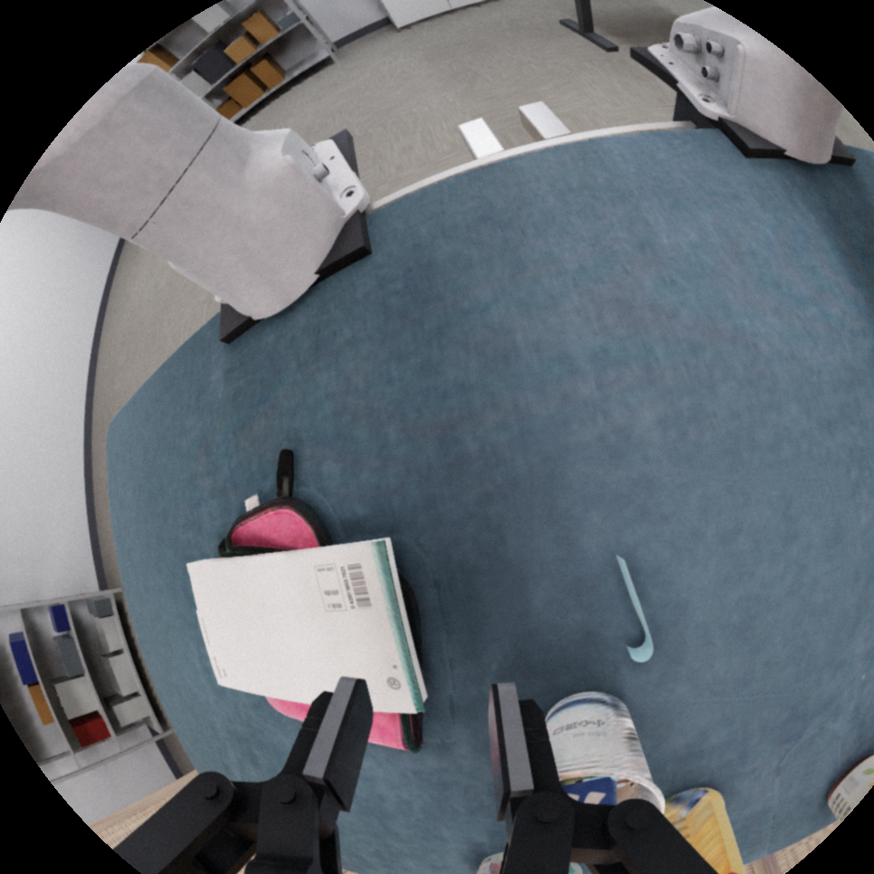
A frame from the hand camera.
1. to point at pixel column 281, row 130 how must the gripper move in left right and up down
Move the gripper 150 millimetres left and 331 millimetres up.
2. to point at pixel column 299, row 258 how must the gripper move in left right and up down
Move the gripper 115 millimetres left and 190 millimetres up.
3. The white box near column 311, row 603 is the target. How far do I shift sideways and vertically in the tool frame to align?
In the gripper's frame, pointing the fingers straight at the white box near column 311, row 603 calls for a shift of 84 millimetres left and 41 millimetres down.
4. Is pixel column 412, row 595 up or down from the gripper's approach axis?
In the gripper frame, pointing straight at pixel column 412, row 595 requires the gripper to move down.
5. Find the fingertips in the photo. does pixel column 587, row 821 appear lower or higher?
In the photo, pixel column 587, row 821 appears lower than the fingertips.
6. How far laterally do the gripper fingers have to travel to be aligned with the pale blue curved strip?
Roughly 114 millimetres right.
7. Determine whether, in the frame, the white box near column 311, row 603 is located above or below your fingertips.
In the frame, the white box near column 311, row 603 is above the fingertips.
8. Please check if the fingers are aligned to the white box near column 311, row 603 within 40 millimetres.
no
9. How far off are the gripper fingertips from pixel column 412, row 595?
About 128 millimetres from pixel column 412, row 595.
